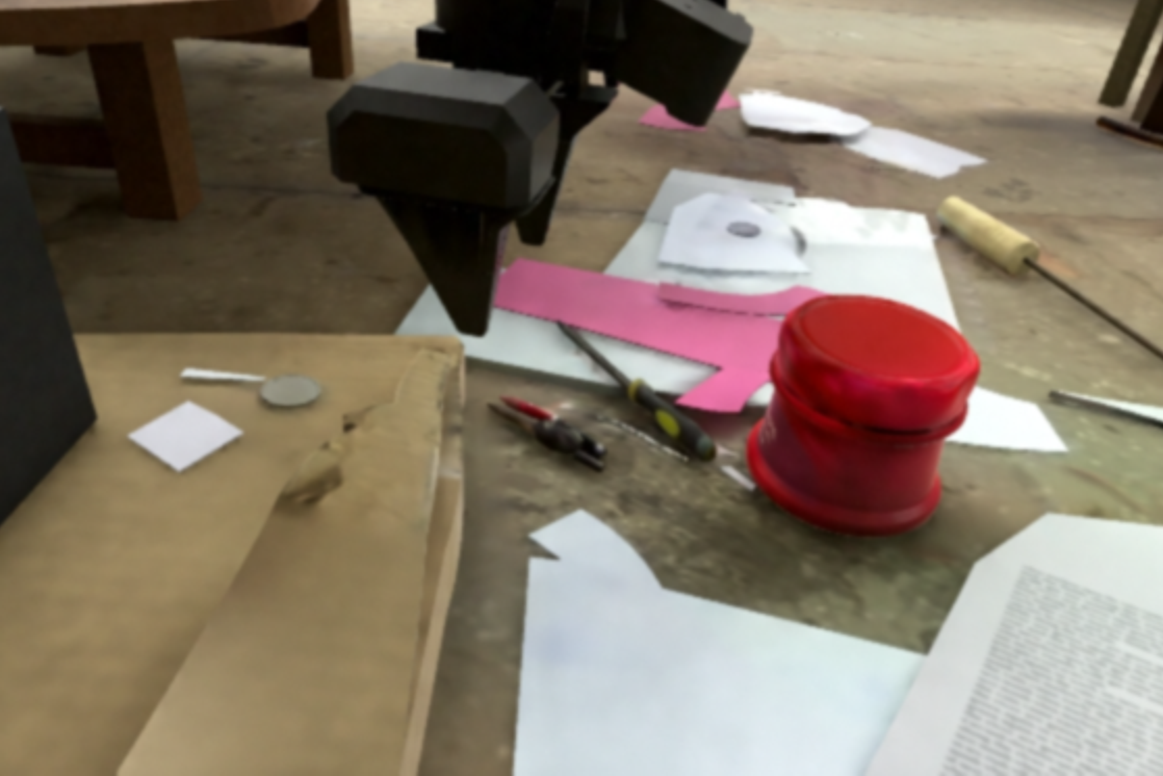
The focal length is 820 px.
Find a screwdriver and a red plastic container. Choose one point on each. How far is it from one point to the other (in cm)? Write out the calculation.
Screwdriver: pixel (695, 444), depth ≈ 39.5 cm
Red plastic container: pixel (793, 454), depth ≈ 36.4 cm
Gap across the image ≈ 3.9 cm
Depth gap = 39.5 - 36.4 = 3.1 cm
Straight-line distance = sqrt(gap across the image^2 + depth gap^2) = sqrt(3.9^2 + 3.1^2) = 5.0 cm
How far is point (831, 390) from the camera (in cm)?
33.7
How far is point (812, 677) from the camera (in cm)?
29.8
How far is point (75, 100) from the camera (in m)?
0.824
